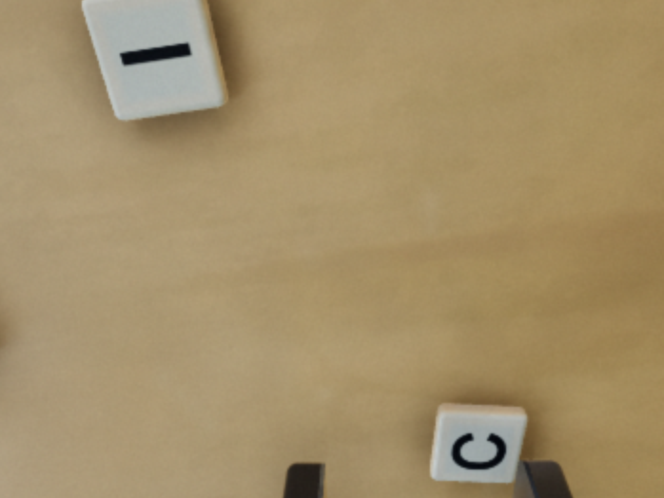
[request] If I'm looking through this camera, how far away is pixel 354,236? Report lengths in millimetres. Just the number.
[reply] 122
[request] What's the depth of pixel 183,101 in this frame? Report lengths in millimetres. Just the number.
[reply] 111
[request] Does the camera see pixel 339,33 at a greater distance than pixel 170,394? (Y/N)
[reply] N
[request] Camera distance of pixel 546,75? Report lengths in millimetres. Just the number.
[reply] 111
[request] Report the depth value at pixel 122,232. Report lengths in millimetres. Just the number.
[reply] 124
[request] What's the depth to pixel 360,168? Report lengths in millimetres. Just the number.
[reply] 118
